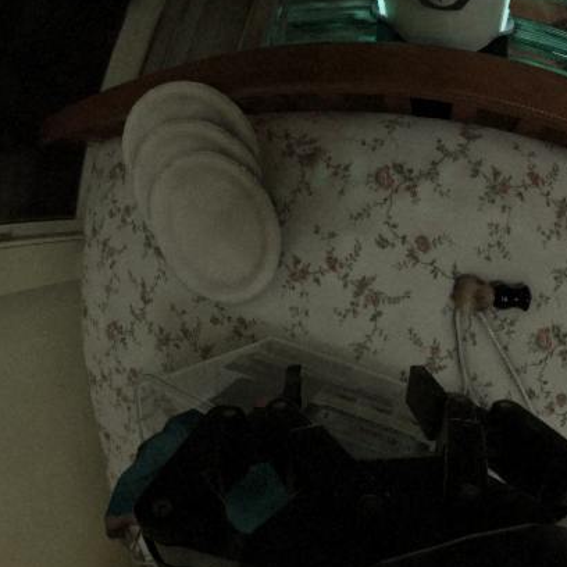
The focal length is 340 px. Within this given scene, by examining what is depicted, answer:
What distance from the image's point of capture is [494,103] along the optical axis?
293 millimetres

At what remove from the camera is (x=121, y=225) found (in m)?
0.656

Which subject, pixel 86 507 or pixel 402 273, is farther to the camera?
pixel 86 507

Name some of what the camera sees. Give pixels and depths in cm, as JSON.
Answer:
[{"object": "shaving brush", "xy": [498, 295], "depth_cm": 38.5}, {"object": "paper plate", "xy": [196, 228], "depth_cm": 54.9}]

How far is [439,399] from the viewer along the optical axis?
12.0 centimetres

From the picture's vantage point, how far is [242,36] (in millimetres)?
1178

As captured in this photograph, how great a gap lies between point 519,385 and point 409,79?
17.61 inches

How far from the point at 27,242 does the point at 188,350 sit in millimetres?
545

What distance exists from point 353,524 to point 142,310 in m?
0.685

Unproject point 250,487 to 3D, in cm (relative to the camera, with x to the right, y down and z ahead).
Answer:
(-3.2, 18.0, 26.1)

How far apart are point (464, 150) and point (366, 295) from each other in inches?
10.45

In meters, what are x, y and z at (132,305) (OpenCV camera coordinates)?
(-0.324, 0.037, 0.675)

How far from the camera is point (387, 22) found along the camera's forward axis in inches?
13.51

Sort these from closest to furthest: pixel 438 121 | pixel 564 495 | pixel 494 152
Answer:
1. pixel 564 495
2. pixel 494 152
3. pixel 438 121

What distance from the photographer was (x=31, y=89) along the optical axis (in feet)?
2.001

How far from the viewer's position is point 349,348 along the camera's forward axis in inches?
20.46

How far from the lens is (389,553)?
0.051m

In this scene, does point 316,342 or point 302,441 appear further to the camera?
point 316,342
